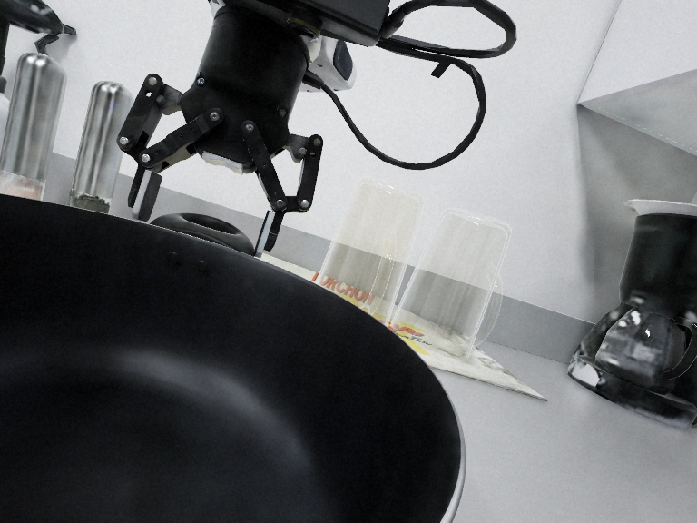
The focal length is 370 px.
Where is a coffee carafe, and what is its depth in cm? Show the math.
Pixel: (630, 351)
Endpoints: (632, 383), (665, 317)
Apparent size = √((665 − 632)² + (383 − 317)²) = 74 px
True size ≈ 11.9 cm
Distance = focal length × true size ÷ apparent size = 370 × 11.9 ÷ 74 = 59.5 cm
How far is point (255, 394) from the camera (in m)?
0.241
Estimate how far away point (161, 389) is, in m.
0.244
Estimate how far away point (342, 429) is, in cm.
19.2
